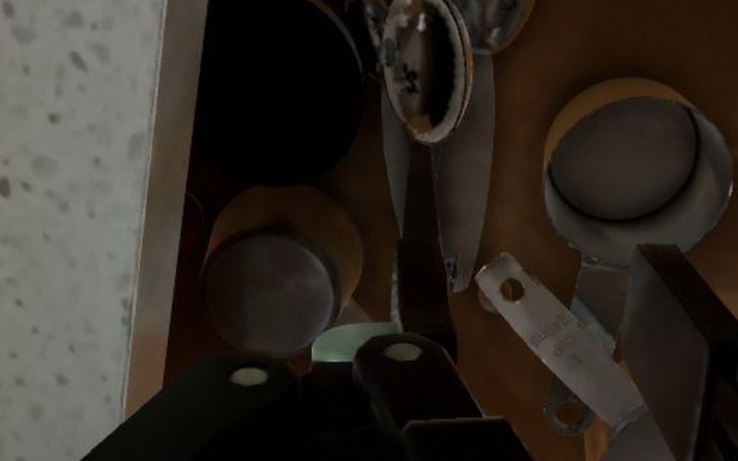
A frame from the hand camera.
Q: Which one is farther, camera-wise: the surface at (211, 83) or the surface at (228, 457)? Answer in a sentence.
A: The more distant is the surface at (211, 83).
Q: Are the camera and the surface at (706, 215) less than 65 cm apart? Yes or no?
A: yes
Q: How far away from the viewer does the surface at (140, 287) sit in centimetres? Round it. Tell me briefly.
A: Estimated at 19 cm.
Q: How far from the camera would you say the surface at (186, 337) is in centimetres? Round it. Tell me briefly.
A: 37 cm.
